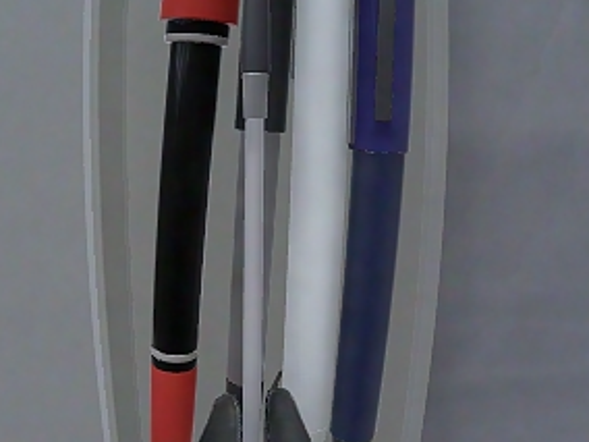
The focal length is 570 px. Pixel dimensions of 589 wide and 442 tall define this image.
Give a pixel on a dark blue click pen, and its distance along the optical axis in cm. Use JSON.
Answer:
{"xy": [374, 121], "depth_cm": 10.5}

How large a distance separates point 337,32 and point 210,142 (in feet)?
0.11

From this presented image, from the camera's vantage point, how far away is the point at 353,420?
0.12 metres

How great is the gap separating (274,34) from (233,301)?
5.5 cm

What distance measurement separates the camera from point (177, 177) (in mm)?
109

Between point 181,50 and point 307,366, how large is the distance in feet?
0.22

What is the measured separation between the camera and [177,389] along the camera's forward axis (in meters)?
0.12

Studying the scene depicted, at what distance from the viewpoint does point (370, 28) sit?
0.10 metres

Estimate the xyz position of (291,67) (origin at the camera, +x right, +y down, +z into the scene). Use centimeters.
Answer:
(0.0, -3.2, 11.5)

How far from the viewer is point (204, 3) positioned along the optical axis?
10.1 cm

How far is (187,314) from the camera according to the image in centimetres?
11.6

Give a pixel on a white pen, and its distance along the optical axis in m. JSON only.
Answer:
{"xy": [312, 333], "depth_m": 0.114}

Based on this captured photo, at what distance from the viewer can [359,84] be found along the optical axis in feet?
0.35

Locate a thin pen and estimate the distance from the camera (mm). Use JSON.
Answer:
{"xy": [251, 355], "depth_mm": 103}

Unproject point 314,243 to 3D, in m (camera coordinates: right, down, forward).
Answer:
(0.004, 0.004, 0.111)

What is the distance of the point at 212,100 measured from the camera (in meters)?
0.11
